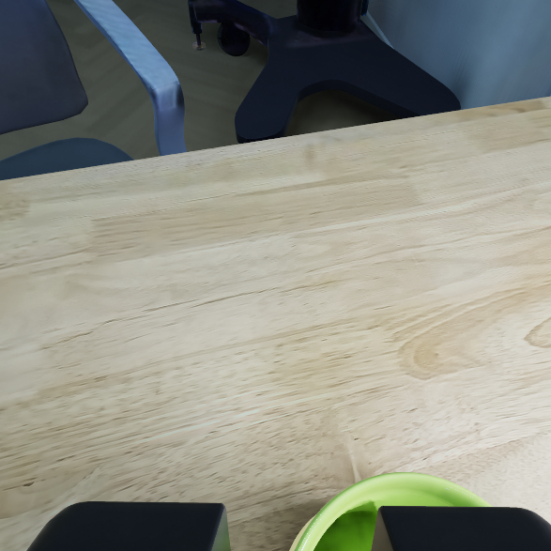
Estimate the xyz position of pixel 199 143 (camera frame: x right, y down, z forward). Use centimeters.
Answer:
(-27.7, -48.5, 151.9)

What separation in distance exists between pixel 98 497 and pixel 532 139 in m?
0.486

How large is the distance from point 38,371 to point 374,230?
0.893 ft

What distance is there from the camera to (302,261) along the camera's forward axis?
322mm

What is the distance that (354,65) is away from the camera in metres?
1.466

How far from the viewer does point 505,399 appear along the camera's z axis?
0.829 ft

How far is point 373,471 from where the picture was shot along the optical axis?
23.1 centimetres

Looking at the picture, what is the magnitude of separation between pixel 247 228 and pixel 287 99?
1.142m

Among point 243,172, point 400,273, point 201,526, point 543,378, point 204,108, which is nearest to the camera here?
point 201,526

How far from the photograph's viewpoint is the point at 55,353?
0.921 ft

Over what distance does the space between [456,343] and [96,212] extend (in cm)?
31.2

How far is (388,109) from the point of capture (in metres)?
1.366

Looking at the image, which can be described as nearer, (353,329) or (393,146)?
(353,329)

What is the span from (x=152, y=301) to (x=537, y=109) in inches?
17.66

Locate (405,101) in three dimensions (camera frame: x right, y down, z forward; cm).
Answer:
(43.5, -57.3, 133.7)

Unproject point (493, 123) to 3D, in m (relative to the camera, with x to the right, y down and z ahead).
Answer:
(0.231, -0.160, 0.421)

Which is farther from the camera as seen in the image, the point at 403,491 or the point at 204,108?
the point at 204,108

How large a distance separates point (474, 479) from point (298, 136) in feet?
1.100

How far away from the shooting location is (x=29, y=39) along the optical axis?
0.673 meters

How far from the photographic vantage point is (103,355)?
0.279 metres

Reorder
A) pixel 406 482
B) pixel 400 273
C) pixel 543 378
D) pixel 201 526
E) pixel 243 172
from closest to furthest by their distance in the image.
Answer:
pixel 201 526, pixel 406 482, pixel 543 378, pixel 400 273, pixel 243 172

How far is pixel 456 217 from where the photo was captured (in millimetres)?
345

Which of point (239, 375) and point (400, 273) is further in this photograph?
point (400, 273)
